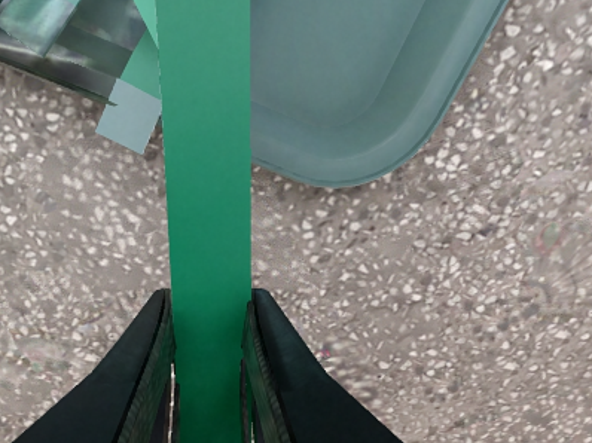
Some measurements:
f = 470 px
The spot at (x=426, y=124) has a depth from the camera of 0.166 m.
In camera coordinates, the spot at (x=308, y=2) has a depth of 0.164 m.
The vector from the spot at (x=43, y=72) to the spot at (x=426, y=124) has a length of 0.123 m.
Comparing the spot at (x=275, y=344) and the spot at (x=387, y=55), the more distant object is the spot at (x=387, y=55).
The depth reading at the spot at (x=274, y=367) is 0.068 m.
